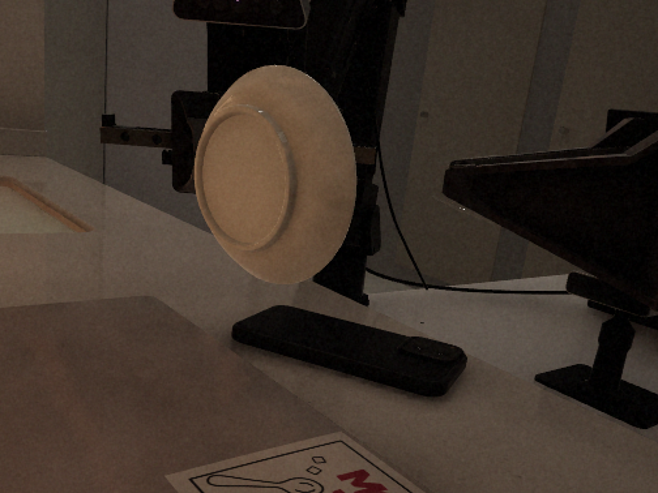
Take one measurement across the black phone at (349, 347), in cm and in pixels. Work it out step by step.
Real span ≈ 16.4 cm
Edge pixels: (240, 320), (459, 375)
Span in pixels = √((459 - 240)² + (375 - 320)²) = 226 px
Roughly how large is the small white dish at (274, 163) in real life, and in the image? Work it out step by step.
Real span ≈ 9.8 cm
Edge pixels: (275, 65), (275, 283)
Span in pixels = 283 - 65 = 218 px
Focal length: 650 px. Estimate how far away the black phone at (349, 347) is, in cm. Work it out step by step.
Distance = focal length · real span / span in pixels = 650 · 16.4 / 226 = 47.2 cm
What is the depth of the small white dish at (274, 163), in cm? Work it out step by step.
Distance = focal length · real span / span in pixels = 650 · 9.8 / 218 = 29.2 cm
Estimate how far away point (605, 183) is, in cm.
22.3
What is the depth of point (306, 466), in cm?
27.6
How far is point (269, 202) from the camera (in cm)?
28.3
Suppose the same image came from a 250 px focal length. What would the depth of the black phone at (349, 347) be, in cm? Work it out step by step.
Distance = focal length · real span / span in pixels = 250 · 16.4 / 226 = 18.1 cm
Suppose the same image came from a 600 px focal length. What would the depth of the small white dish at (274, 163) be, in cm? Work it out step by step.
Distance = focal length · real span / span in pixels = 600 · 9.8 / 218 = 27.0 cm
